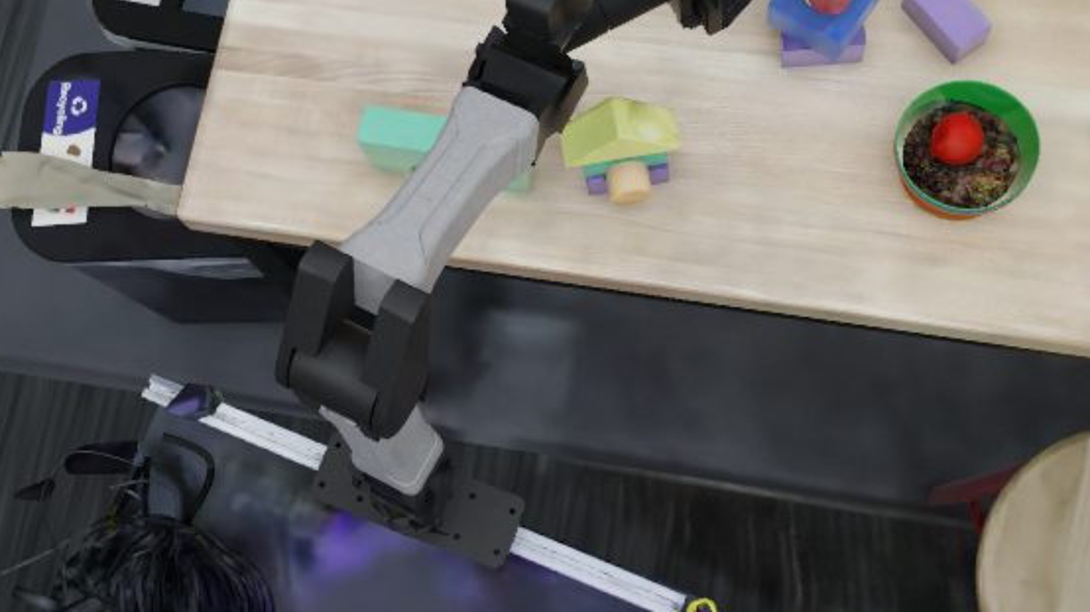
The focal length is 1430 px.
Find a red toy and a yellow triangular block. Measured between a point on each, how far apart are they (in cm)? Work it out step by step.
Red toy: pixel (967, 140), depth ~ 123.2 cm
Yellow triangular block: pixel (583, 138), depth ~ 125.3 cm
Gap in the image plane ~ 32.9 cm
Depth gap = 125.3 - 123.2 = 2.1 cm
Total distance = sqrt(gap in the image plane**2 + depth gap**2) = sqrt(32.9**2 + 2.1**2) = 33.0 cm
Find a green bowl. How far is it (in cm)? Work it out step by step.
Pixel: (943, 95)
Edges: (895, 145), (1040, 145)
Size in pixels = 1040 - 895 = 145 px
Physical size ~ 11.9 cm
Depth = focal length * physical size / size in pixels = 1430 * 11.9 / 145 = 117.4 cm
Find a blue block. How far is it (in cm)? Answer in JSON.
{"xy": [789, 4], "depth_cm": 128.5}
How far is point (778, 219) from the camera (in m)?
1.306
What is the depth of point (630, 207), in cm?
133.0
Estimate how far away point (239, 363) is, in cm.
238.9
